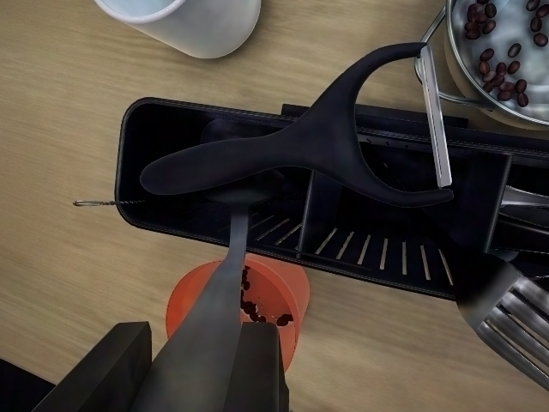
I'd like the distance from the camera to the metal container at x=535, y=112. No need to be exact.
0.25 metres
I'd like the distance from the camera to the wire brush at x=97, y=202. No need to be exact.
0.19 metres
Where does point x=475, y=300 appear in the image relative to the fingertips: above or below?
above
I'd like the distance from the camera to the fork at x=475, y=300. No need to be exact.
0.15 metres
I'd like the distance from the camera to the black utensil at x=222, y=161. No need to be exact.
0.17 metres
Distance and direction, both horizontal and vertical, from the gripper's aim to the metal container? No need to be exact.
right by 0.17 metres; up by 0.07 metres
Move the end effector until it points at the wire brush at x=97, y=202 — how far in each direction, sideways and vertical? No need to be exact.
left by 0.07 metres; up by 0.02 metres
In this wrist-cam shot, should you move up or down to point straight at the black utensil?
up
